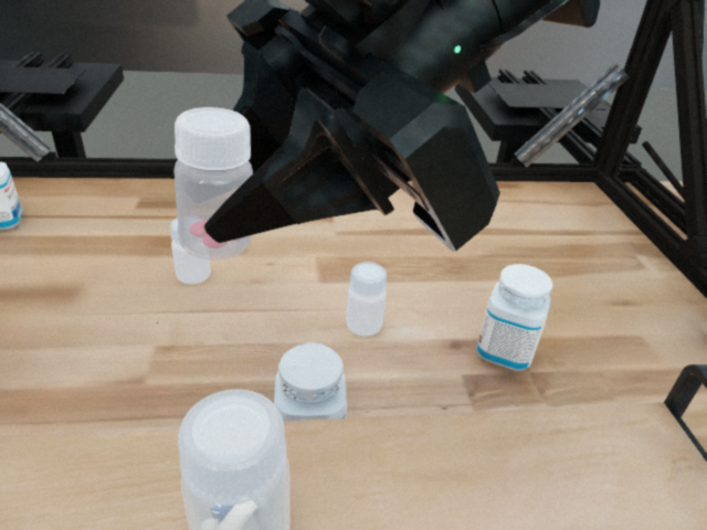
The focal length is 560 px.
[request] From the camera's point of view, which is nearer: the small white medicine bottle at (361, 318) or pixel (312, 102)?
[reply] pixel (312, 102)
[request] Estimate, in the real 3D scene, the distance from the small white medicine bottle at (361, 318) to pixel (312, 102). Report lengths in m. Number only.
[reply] 0.302
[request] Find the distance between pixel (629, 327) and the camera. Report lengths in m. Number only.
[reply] 0.541
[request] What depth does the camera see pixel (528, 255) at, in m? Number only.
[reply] 0.633
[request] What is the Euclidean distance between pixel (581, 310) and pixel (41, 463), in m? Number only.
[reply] 0.487
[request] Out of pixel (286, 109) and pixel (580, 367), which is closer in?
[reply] pixel (286, 109)
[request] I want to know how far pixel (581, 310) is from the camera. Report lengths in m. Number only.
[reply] 0.558
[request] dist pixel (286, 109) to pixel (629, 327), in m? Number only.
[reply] 0.424
